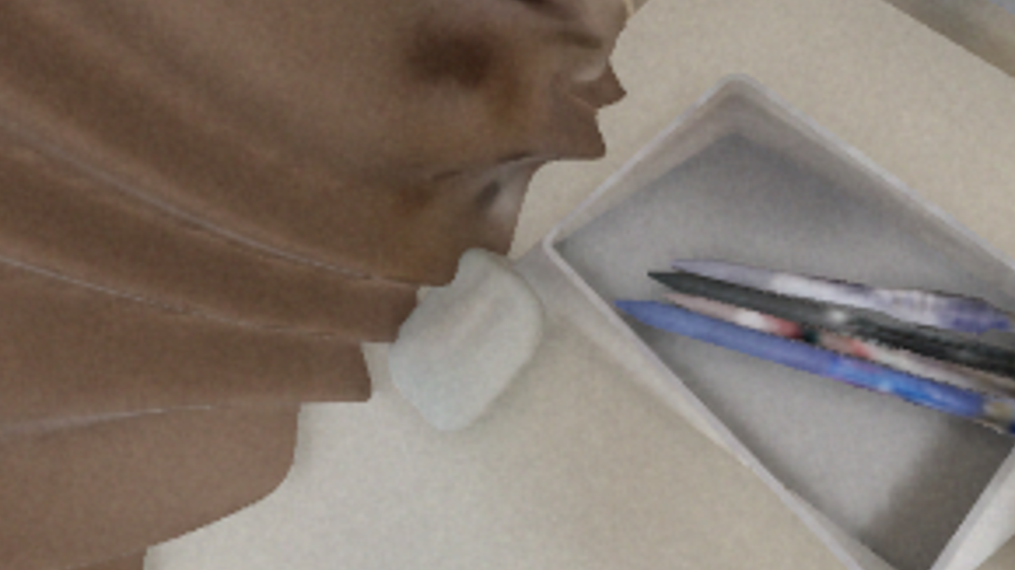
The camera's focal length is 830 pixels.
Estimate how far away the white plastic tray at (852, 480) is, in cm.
28.4
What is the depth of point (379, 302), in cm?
34.1
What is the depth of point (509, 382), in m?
0.351
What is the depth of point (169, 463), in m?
0.322
